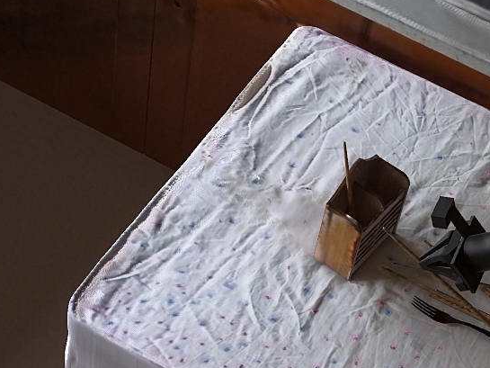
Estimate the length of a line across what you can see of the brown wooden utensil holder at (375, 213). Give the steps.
Physical span ≈ 19.9 cm
Edge pixels: (327, 267), (395, 166)
Span in pixels = sqrt((395 - 327)^2 + (267 - 166)^2) = 122 px
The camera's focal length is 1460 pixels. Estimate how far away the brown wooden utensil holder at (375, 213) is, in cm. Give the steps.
Depth = focal length * physical span / span in pixels = 1460 * 19.9 / 122 = 238.1 cm
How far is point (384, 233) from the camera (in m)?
2.444
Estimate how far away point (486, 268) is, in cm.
217.3
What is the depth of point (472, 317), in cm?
238.6
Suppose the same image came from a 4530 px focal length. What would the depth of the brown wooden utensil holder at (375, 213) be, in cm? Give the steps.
Depth = focal length * physical span / span in pixels = 4530 * 19.9 / 122 = 738.9 cm
